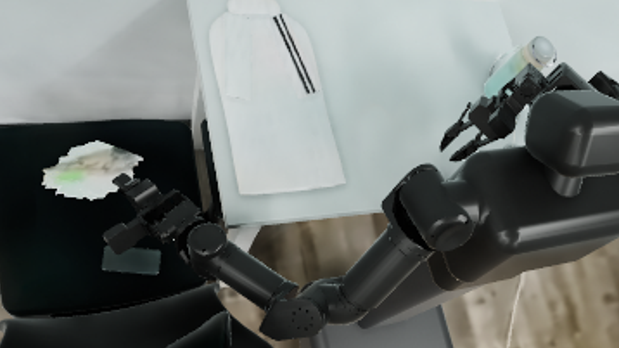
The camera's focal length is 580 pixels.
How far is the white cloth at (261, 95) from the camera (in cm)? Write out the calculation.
Actual size ≈ 24.1 cm
Edge pixels: (223, 103), (320, 83)
Apparent size = √((320 - 223)² + (103 - 83)²) = 99 px
Depth = focal length · actual size / apparent size = 580 · 24.1 / 99 = 141.2 cm
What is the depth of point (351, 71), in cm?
147.6
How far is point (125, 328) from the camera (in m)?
1.262
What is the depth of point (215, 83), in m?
1.333
